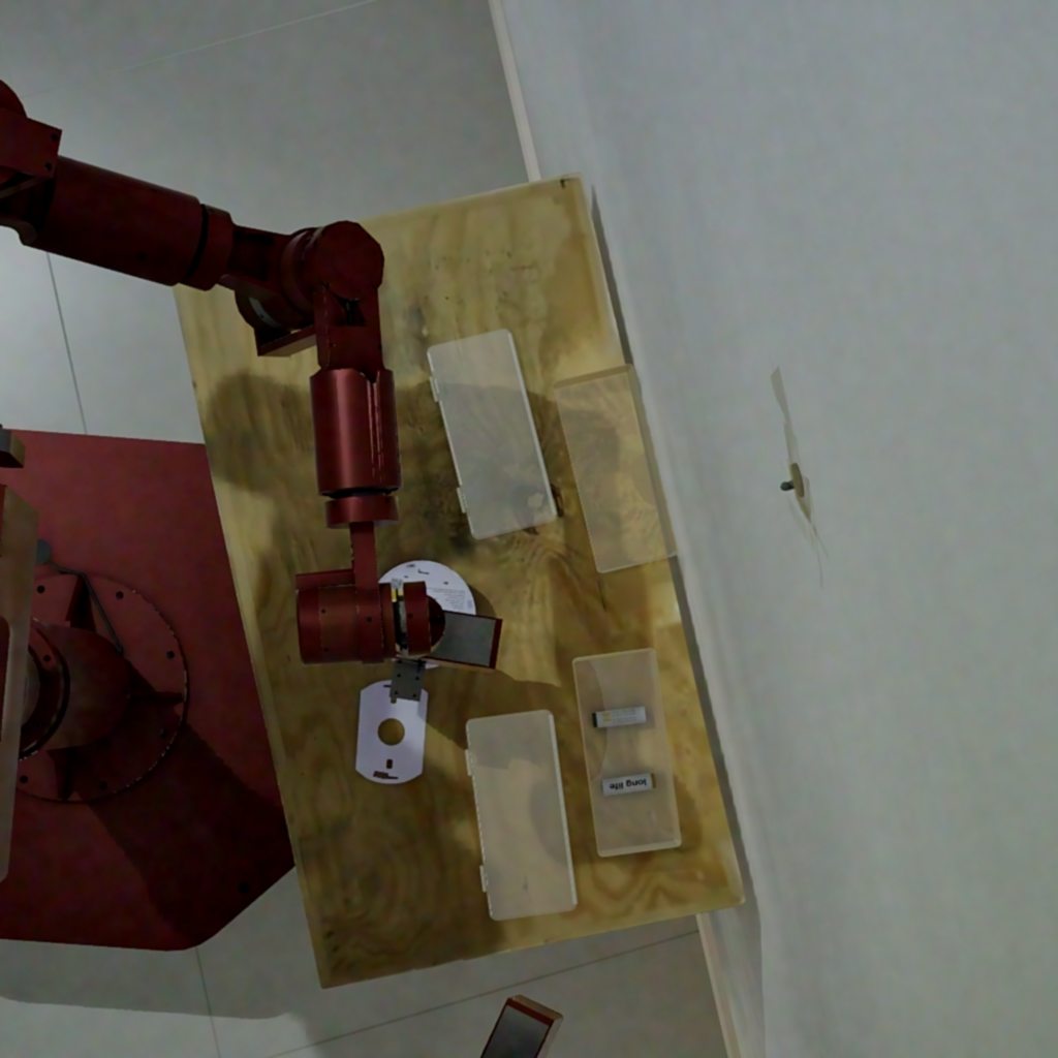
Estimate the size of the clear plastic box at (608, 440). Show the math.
Real span ≈ 18.1 cm
Edges: (592, 372), (638, 563)
Span in the image = √((638 − 592)² + (563 − 372)²) = 196 px
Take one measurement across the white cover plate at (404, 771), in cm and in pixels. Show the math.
Real span ≈ 6.0 cm
Edges: (358, 729), (424, 734)
Span in the image = √((424 − 358)² + (734 − 729)²) = 66 px
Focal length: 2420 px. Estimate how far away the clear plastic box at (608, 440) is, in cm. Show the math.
Depth = focal length × real span ÷ span in the image = 2420 × 18.1 ÷ 196 = 223.5 cm
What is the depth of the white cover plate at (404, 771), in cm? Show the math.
Depth = focal length × real span ÷ span in the image = 2420 × 6.0 ÷ 66 = 220.0 cm
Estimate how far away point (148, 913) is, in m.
2.663
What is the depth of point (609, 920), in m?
2.205
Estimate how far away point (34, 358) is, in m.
2.928
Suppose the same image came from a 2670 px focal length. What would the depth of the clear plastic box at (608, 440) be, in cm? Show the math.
Depth = focal length × real span ÷ span in the image = 2670 × 18.1 ÷ 196 = 246.6 cm
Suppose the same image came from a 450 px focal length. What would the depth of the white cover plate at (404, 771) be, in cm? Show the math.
Depth = focal length × real span ÷ span in the image = 450 × 6.0 ÷ 66 = 40.9 cm
